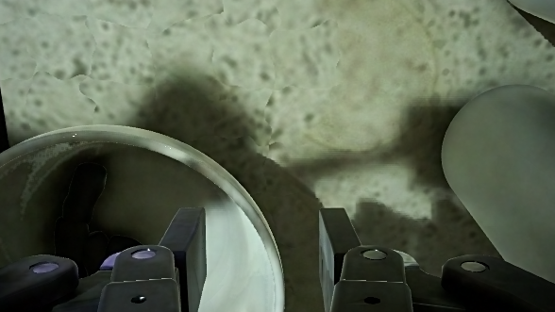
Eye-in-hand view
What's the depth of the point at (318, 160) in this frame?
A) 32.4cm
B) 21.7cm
A
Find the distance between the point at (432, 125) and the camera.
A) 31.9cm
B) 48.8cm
A
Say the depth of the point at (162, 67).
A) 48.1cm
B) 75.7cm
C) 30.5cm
C
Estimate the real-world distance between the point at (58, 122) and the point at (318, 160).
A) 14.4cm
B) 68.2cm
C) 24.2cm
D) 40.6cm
A
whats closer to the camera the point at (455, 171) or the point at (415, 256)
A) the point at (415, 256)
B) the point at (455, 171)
B
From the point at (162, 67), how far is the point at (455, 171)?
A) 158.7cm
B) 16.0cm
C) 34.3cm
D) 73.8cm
B
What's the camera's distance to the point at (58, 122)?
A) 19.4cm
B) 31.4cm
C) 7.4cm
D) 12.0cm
B
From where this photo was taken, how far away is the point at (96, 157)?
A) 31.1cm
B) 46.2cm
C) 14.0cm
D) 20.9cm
A
